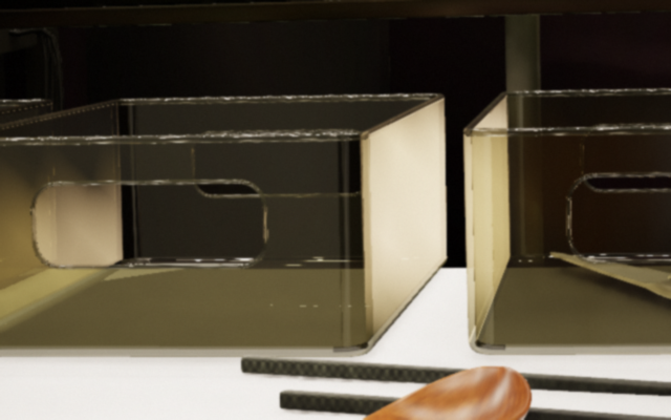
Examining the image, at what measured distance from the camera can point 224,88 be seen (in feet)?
7.510

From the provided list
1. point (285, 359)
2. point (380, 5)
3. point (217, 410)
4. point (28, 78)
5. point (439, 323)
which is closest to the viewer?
point (217, 410)

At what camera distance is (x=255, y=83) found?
224.4cm

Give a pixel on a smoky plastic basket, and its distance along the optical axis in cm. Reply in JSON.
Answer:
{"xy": [73, 216], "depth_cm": 95.3}

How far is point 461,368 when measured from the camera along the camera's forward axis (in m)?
0.750

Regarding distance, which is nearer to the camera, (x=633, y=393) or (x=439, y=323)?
(x=633, y=393)

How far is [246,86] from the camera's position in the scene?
2.257 metres

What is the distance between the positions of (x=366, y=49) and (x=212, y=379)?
1362 mm

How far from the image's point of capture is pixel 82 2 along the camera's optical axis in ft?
5.521

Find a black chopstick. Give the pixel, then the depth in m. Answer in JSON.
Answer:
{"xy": [324, 368], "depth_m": 0.735}

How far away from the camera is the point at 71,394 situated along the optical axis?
72.1 centimetres

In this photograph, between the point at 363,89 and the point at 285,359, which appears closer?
the point at 285,359

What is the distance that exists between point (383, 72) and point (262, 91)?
0.196 metres

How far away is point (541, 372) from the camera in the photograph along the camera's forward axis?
0.737m

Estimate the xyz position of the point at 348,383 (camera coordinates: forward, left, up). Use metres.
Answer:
(0.727, -0.004, -0.056)

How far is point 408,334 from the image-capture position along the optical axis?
82.5 cm

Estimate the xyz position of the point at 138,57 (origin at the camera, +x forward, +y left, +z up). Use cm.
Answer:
(241.2, 21.2, 16.5)

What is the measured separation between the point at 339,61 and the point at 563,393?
4.728 feet

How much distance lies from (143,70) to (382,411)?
1808 mm
